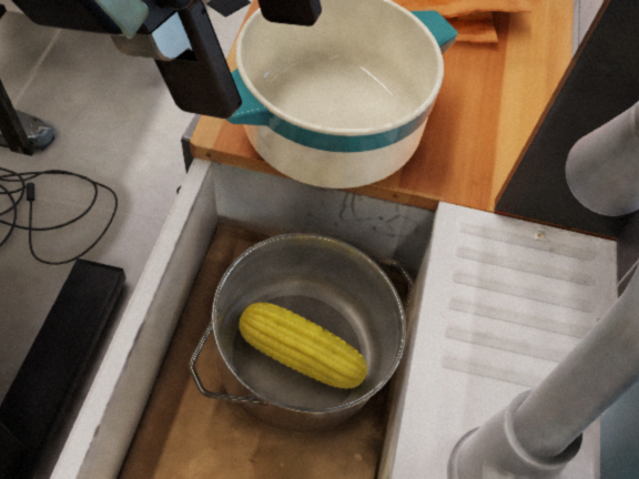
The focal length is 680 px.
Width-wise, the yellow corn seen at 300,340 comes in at 3 centimetres.
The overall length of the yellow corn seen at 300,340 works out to 9 centimetres.
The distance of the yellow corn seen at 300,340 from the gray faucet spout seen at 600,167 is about 24 centimetres.
